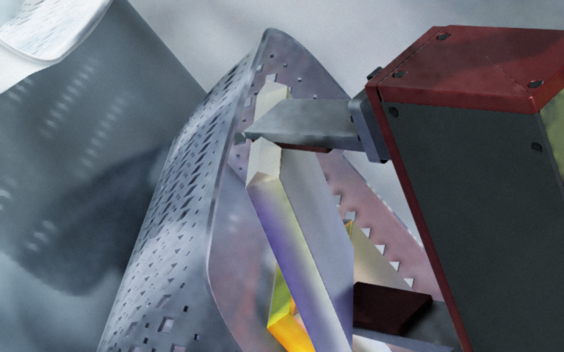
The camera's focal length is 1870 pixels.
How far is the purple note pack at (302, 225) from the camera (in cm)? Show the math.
Real size ≈ 8.9 cm
Opposite edges: (267, 140), (352, 345)
Size in pixels = √((352 - 267)² + (345 - 140)²) = 222 px
Distance from the camera = focal length · real size / size in pixels = 1870 · 8.9 / 222 = 75.0 cm
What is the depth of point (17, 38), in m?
0.785
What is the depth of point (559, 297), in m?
0.639
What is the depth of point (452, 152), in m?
0.633
